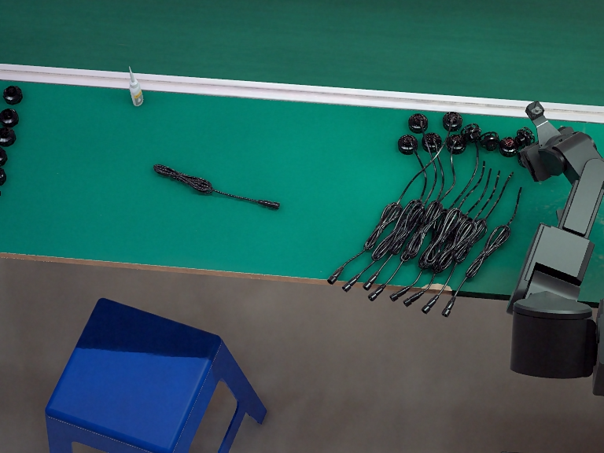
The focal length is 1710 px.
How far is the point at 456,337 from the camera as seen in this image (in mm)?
3944

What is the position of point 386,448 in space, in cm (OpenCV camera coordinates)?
(18.9, 49.7, 382.3)

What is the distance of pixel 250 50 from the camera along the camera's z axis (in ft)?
11.437

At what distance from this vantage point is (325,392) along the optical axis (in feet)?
12.786

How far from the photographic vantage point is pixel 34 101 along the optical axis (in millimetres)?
3453

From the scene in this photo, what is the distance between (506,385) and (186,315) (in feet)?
2.498

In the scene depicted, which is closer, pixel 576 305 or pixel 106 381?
pixel 576 305

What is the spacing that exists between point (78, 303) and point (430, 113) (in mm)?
1106

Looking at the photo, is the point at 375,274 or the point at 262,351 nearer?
the point at 375,274

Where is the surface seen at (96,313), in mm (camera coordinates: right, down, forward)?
(-424, 179, 3520)

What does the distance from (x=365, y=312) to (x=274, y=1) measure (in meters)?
0.829

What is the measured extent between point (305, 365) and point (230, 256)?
29.28 inches

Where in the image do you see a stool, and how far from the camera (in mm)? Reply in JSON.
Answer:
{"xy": [161, 400], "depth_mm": 3416}

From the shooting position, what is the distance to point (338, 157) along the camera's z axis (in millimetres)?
3345

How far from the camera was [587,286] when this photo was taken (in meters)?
3.176

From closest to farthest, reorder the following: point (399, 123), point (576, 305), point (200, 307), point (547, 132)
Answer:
point (576, 305) → point (547, 132) → point (399, 123) → point (200, 307)

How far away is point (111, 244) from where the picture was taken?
3281 mm

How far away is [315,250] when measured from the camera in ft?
10.656
